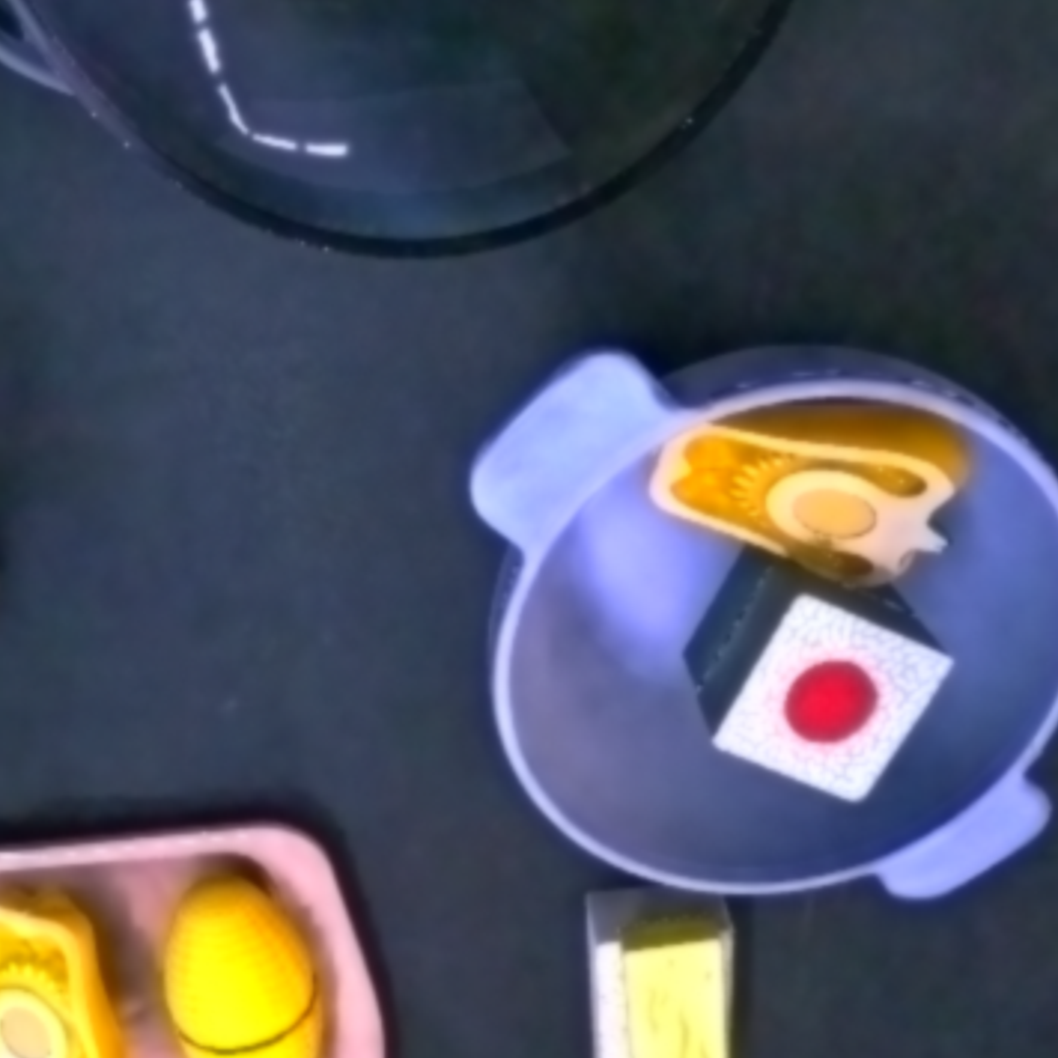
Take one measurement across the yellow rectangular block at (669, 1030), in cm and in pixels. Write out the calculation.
Actual span: about 2.5 cm
Endpoints: (629, 1034), (723, 1025)
Apparent span = sqrt((723 - 629)^2 + (1034 - 1025)^2) = 94 px
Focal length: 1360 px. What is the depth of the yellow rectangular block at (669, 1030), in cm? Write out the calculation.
Distance = focal length * actual span / apparent span = 1360 * 2.5 / 94 = 36.2 cm
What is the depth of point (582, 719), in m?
0.317
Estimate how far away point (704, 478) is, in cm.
28.0
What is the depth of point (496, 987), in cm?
39.3
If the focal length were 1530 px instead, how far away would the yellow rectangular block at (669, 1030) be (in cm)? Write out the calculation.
Distance = focal length * actual span / apparent span = 1530 * 2.5 / 94 = 40.7 cm
